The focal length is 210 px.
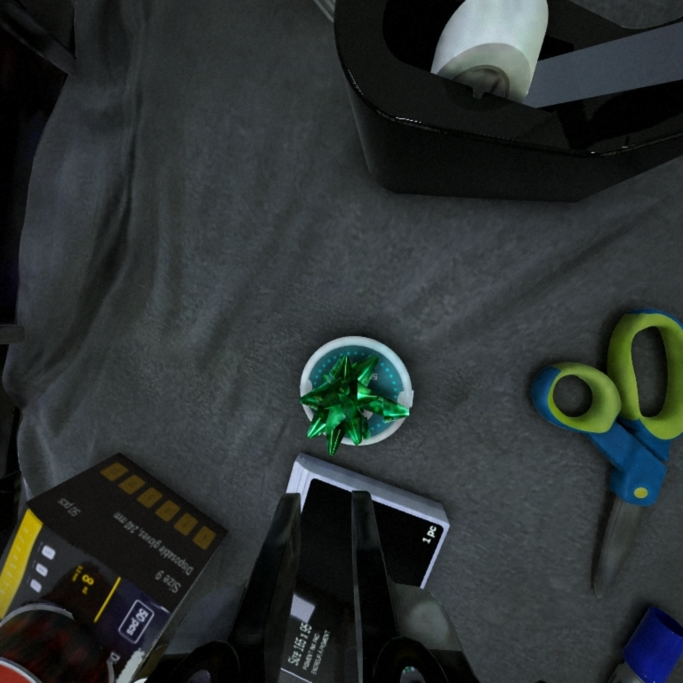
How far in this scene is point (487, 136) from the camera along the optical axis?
0.091 metres

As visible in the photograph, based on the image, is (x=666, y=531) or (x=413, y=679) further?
(x=666, y=531)

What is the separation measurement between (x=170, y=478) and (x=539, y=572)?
31.8 centimetres

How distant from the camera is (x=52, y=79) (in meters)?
0.170

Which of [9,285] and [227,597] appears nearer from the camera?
[227,597]

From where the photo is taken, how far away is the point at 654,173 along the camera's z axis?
0.125 m

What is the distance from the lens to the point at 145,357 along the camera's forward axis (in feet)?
0.614

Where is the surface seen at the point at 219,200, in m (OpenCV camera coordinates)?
(-0.094, -0.108, 0.162)

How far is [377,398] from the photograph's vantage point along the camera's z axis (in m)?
0.132

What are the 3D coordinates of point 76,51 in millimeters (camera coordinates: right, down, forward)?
(-191, -210, 153)

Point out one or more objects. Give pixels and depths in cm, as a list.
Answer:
- black glove box [74,535]: 14.8 cm
- green gift bow [333,406]: 11.9 cm

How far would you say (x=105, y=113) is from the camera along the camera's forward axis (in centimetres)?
15.9

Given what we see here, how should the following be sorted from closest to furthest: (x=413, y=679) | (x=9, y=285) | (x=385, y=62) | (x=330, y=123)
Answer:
1. (x=413, y=679)
2. (x=385, y=62)
3. (x=330, y=123)
4. (x=9, y=285)

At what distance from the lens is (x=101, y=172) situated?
165 mm

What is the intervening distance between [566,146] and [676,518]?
0.250m

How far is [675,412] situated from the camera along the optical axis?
0.129m

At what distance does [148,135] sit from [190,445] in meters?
0.255

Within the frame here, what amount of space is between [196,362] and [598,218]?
30.3 cm
